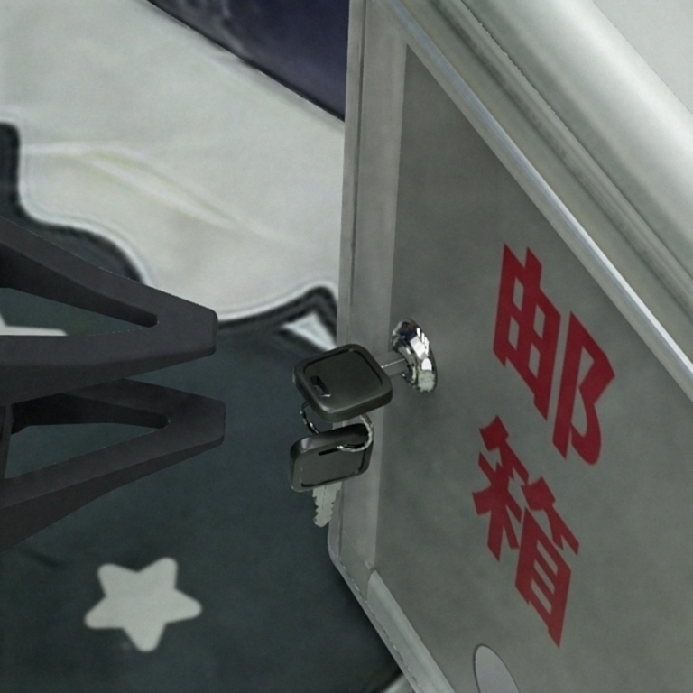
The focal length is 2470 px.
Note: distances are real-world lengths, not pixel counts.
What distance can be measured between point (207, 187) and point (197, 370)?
88 millimetres

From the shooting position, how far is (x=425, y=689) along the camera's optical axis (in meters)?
0.72

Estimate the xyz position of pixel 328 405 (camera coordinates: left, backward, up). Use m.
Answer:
(0.004, -0.628, -0.015)

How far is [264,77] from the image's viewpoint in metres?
0.93

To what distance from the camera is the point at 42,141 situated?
35.54 inches

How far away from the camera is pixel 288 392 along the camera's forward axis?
2.704 feet

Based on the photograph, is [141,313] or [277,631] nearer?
[141,313]

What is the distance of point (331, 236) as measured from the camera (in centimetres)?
87.4

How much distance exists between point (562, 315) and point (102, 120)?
1.278ft

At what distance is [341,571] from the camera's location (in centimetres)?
75.8

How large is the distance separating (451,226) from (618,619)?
4.02 inches

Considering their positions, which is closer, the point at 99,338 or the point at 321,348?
the point at 99,338

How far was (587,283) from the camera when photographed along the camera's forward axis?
1.765 ft

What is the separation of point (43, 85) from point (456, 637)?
32.7 cm

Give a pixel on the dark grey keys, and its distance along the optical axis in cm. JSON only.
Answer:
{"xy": [345, 458], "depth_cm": 65.1}

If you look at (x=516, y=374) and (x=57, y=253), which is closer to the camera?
(x=516, y=374)

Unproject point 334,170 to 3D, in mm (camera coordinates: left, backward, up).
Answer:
(4, -897, 64)

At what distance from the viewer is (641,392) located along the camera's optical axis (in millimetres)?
532
